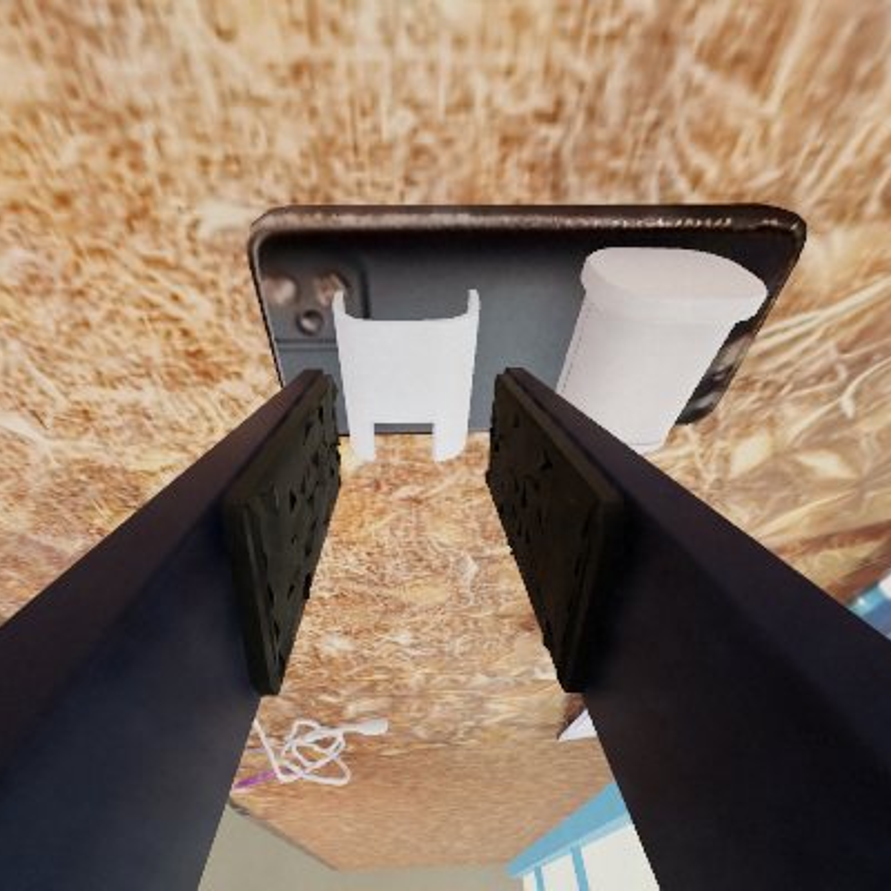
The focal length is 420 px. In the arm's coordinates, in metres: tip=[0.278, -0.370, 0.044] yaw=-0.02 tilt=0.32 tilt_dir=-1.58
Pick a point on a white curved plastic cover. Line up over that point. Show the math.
White curved plastic cover: at (390, 375)
Spot straight below the gripper: (411, 340)
Gap right in the picture ≈ -0.006 m
Gap up in the picture ≈ -0.011 m
Picture right, in the arm's axes = (cos(yaw), sin(yaw)) = (cos(-0.02), sin(-0.02)) = (1.000, -0.020)
Picture up, in the arm's axes = (-sin(yaw), cos(yaw)) = (0.020, 1.000)
Move = gap right × picture right + gap up × picture up = -0.006 × (1.000, -0.020) + (-0.011) × (0.020, 1.000) = (-0.006, -0.011) m
Target = tip + move = (0.278, -0.370) + (-0.006, -0.011) = (0.272, -0.381) m
Length of the move = √((-0.006)² + (-0.011)²) = 0.013 m
Lined up before the move (within 0.02 m)? 0.013 < 0.02, so yes
